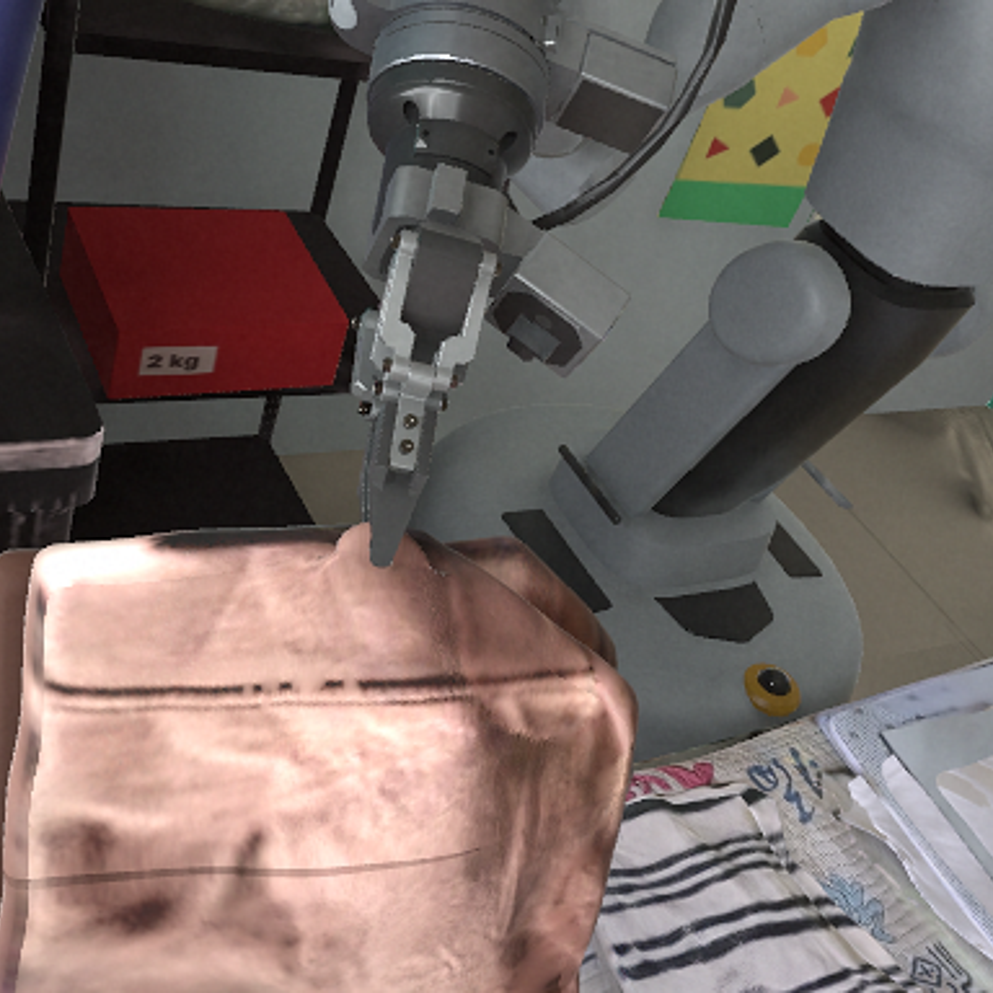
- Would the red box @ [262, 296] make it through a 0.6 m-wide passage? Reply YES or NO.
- YES
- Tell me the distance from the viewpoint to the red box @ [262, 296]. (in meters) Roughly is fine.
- 1.4 m
